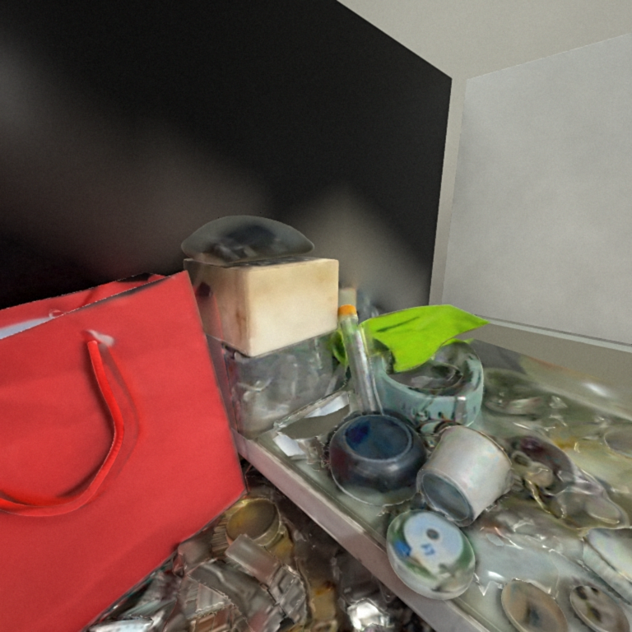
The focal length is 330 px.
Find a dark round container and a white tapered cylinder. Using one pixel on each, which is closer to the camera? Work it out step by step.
Dark round container: pixel (358, 457), depth ~ 16.6 cm
White tapered cylinder: pixel (473, 479), depth ~ 14.5 cm
Depths: 14.5 < 16.6
Closer to the camera: white tapered cylinder
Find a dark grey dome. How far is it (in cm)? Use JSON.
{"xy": [211, 243], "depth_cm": 19.4}
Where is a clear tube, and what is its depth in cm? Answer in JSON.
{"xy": [356, 363], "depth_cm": 22.5}
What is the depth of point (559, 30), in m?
0.66
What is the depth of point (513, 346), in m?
0.33
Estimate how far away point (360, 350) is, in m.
0.23
